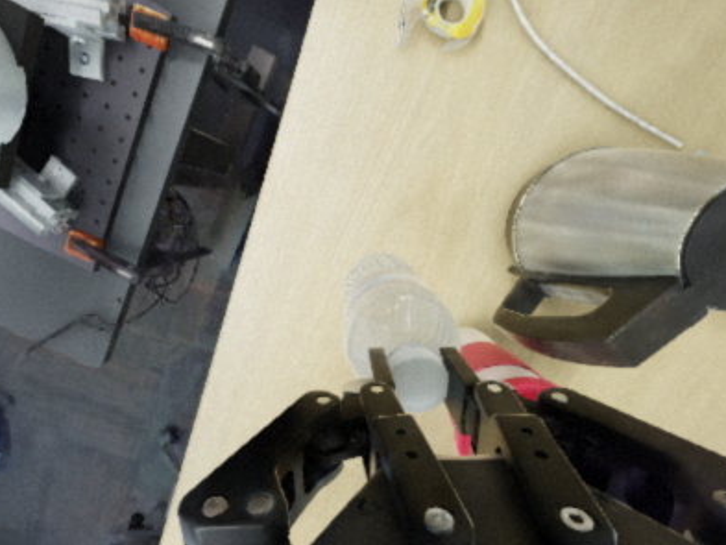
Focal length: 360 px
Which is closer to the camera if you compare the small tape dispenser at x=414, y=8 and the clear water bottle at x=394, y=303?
The nearer one is the clear water bottle.
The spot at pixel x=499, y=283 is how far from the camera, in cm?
41.5 cm, roughly.
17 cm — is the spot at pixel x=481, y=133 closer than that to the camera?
no
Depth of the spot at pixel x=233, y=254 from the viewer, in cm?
Estimated at 121.5 cm.
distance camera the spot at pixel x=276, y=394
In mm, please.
That's 431 mm.
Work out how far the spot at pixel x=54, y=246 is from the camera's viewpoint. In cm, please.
42.0 cm or so.
